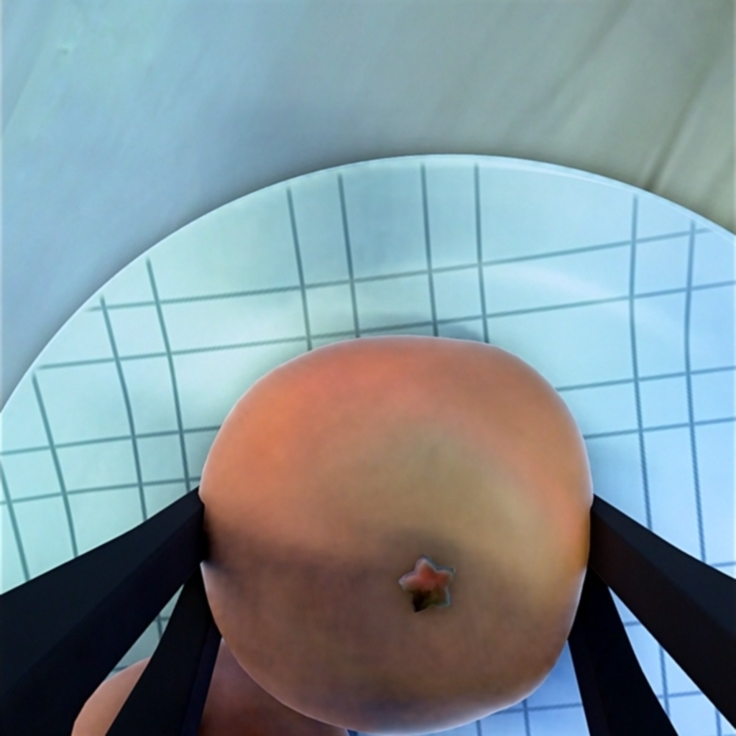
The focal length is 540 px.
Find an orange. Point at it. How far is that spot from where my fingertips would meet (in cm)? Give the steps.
Where the fingertips would meet: at (396, 494), depth ~ 11.5 cm
Orange: at (392, 601), depth ~ 7.7 cm
Ahead = object depth - fingertip depth = 7.7 - 11.5 = -3.8 cm
Right of the fingertips ~ -0.3 cm
Down from the fingertips ~ 0.6 cm
Distance = sqrt(ahead**2 + right**2 + down**2) = sqrt((-3.8)**2 + (-0.3)**2 + 0.6**2) = 3.9 cm
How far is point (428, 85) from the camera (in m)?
0.136
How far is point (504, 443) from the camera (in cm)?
8.4
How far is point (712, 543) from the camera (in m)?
0.135
